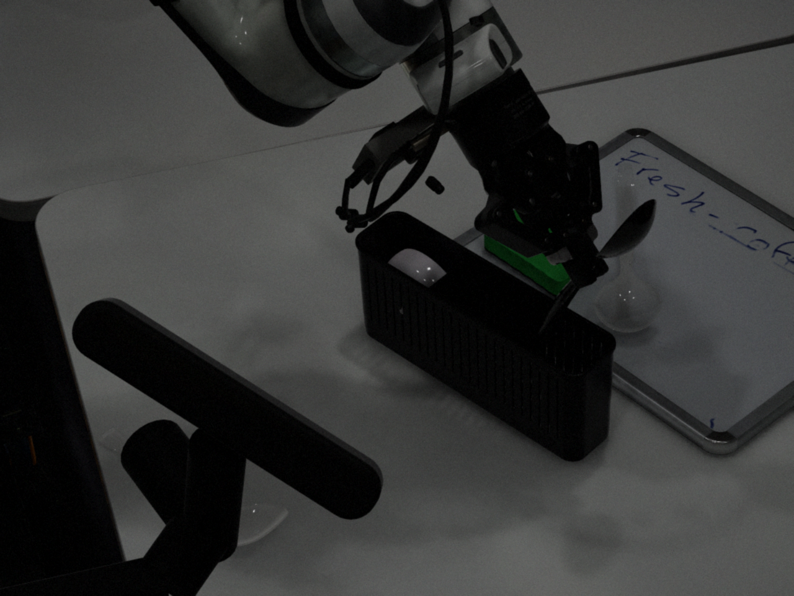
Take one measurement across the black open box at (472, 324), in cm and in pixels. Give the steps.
Physical span ≈ 26.6 cm
Edges: (357, 251), (610, 411)
Span in the image = √((610 - 357)² + (411 - 251)²) = 299 px
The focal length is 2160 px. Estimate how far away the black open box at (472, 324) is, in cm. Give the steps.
Distance = focal length × physical span / span in the image = 2160 × 26.6 / 299 = 192.2 cm
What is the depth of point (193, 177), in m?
2.171
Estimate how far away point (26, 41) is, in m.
2.358
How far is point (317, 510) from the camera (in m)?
1.843
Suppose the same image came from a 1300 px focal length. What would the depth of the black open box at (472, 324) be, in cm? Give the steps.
Distance = focal length × physical span / span in the image = 1300 × 26.6 / 299 = 115.7 cm
